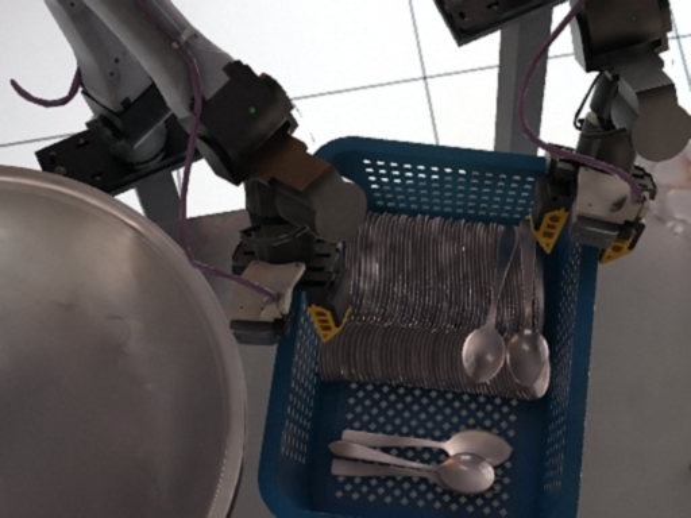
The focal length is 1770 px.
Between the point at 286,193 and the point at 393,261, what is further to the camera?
the point at 393,261

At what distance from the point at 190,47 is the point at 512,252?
0.444 metres

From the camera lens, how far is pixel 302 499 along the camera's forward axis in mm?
1696

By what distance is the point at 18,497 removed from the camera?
1.736m

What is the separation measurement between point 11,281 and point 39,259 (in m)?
0.043

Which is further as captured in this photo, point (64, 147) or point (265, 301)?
point (64, 147)

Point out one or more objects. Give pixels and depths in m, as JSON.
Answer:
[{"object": "tablespoon", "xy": [355, 344], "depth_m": 1.755}]

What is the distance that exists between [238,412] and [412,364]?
19.9 cm

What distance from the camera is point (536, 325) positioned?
1.752 m

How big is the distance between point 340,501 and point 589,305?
1.003 ft

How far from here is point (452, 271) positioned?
1.785 m

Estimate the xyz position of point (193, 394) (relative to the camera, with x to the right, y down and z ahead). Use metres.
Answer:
(-0.146, 0.131, 1.706)

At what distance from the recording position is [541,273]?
178.2cm

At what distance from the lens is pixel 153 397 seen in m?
1.756

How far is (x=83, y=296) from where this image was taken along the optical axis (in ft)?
5.868

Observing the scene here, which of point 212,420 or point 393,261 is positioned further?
point 393,261

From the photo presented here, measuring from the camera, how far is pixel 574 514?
5.252 feet

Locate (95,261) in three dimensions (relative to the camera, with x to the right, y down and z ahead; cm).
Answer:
(-24.9, 0.2, 175.9)
